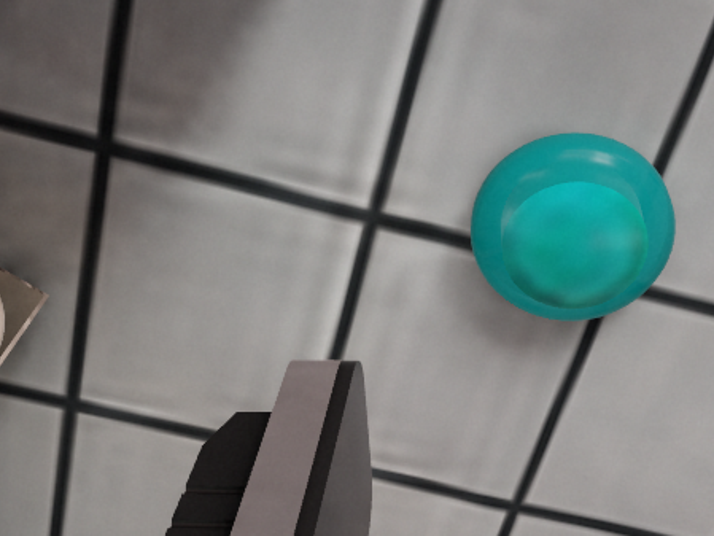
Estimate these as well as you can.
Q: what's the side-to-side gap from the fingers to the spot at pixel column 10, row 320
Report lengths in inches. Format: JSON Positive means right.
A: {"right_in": -3.4}
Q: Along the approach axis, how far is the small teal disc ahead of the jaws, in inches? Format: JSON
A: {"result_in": 1.6}
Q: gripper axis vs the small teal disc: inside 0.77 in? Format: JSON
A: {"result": true}
